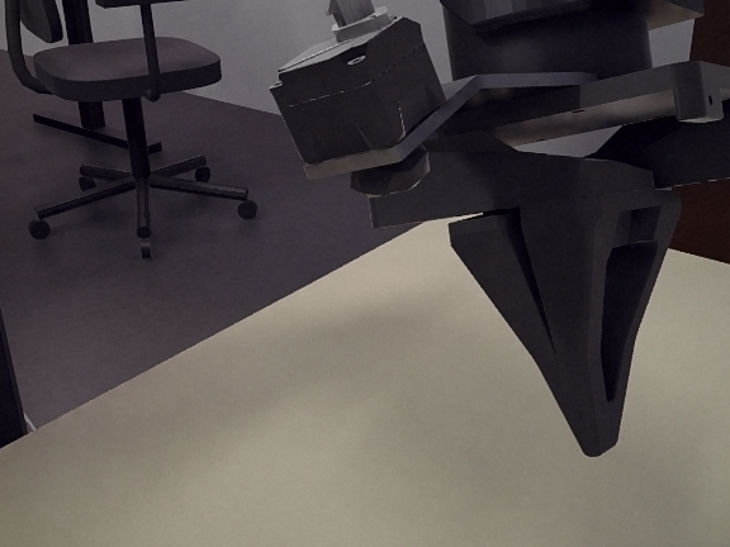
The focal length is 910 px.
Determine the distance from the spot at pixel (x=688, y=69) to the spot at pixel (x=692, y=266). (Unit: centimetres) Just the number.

45

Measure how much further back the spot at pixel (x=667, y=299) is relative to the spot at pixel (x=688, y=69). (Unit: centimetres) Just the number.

37

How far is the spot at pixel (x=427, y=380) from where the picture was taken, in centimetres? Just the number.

50

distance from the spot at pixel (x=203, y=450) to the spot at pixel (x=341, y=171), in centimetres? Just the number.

29

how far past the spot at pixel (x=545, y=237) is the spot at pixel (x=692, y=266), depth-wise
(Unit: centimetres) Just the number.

39

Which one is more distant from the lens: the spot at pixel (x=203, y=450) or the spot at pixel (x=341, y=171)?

spot at pixel (x=203, y=450)

